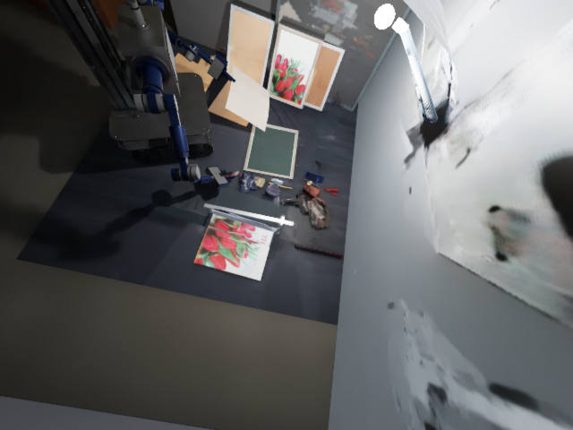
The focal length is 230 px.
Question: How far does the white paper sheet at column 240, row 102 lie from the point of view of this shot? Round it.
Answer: around 1.7m

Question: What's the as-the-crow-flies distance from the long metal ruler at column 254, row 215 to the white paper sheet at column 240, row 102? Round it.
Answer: around 0.8m

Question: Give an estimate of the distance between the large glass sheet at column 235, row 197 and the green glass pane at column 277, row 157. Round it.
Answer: around 0.5m

